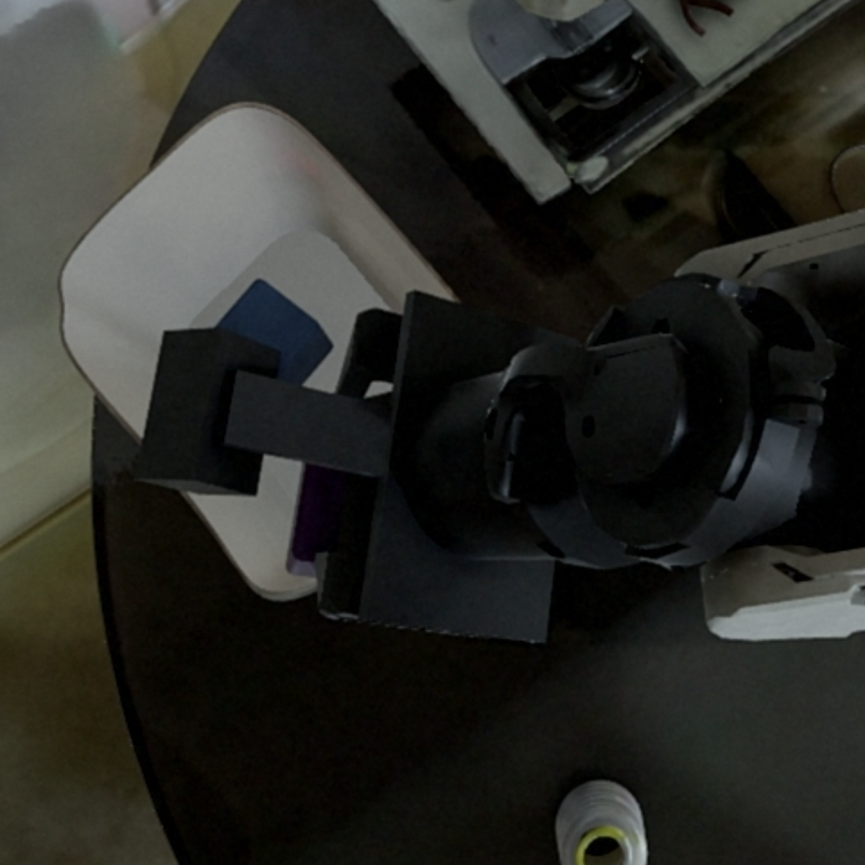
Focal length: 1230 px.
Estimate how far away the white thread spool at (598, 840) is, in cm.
55.1
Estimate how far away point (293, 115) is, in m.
0.740
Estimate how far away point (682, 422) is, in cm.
26.2
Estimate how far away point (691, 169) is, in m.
0.737
